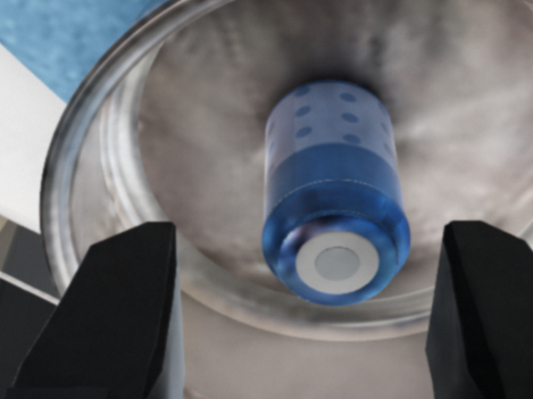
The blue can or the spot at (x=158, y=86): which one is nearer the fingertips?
The answer is the blue can.

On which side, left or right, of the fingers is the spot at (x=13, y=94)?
It's left for the spot at (x=13, y=94).

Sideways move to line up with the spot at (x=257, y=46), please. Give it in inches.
0.3 in left or so.

